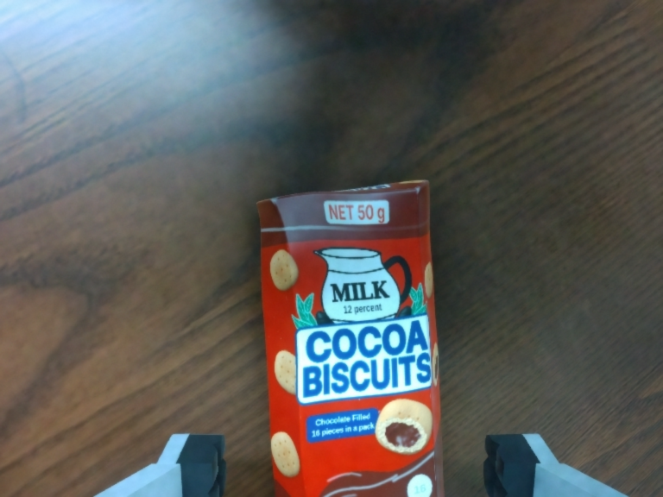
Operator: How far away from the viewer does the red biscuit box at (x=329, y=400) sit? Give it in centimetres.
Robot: 21.8 centimetres
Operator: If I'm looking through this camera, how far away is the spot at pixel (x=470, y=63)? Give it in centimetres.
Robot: 27.4 centimetres
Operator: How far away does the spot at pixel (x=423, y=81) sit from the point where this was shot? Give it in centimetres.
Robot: 26.8 centimetres
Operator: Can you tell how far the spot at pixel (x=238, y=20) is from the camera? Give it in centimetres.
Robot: 24.3 centimetres
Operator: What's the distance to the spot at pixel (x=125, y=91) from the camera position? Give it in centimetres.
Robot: 23.2 centimetres
